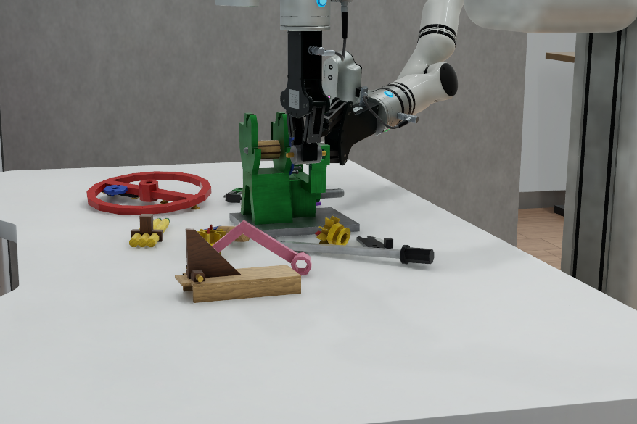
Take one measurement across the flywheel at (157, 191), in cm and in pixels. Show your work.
True size: about 17.4 cm
Endpoints: (87, 198), (211, 187)
Size in the image = sqrt((211 - 87)^2 + (198 - 187)^2) = 124 px
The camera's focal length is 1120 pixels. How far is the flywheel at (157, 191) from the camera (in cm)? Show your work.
Distance from the camera = focal length * true size / size in the image = 1120 * 17.4 / 124 = 157.2 cm
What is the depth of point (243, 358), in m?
0.951
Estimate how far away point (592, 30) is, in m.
1.448
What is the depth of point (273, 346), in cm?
98.1
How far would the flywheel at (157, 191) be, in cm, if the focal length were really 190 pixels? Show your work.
Distance from the camera = focal length * true size / size in the image = 190 * 17.4 / 124 = 26.7 cm
